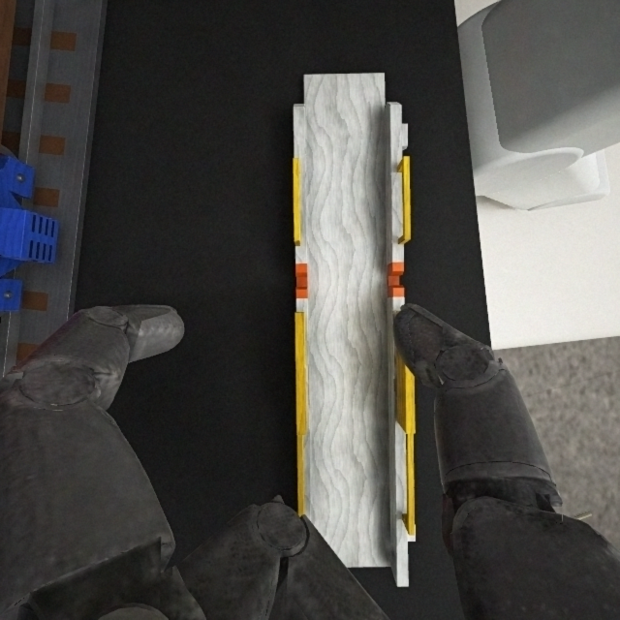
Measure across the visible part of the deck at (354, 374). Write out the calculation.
Actual size ≈ 27.4 cm
Edge pixels: (351, 73), (357, 566)
Size in pixels = √((357 - 351)² + (566 - 73)²) = 493 px
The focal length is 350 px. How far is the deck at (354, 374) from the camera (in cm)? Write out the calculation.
Distance = focal length × actual size / size in pixels = 350 × 27.4 / 493 = 19.5 cm
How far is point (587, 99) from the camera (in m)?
0.280
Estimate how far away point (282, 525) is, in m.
0.085
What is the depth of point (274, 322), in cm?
20.0
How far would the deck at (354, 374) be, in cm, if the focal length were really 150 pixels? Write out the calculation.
Distance = focal length × actual size / size in pixels = 150 × 27.4 / 493 = 8.3 cm
